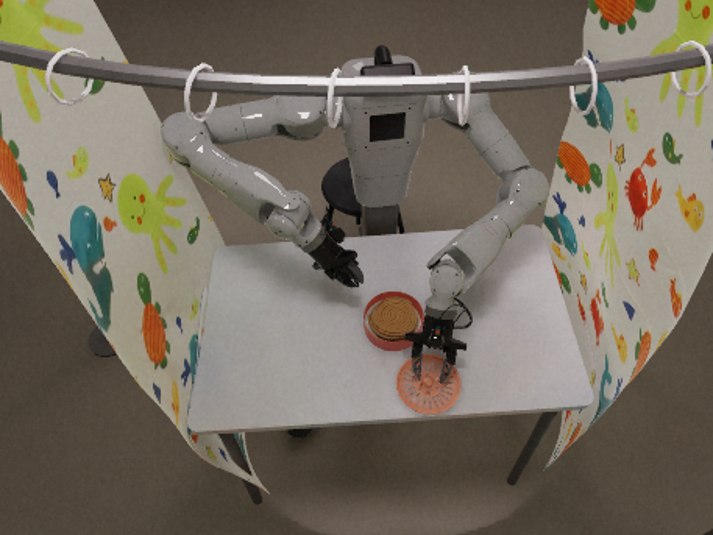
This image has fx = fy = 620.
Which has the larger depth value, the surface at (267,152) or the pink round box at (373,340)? The surface at (267,152).
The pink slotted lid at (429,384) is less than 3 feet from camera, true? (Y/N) N.
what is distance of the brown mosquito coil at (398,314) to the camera Around 5.3 feet.
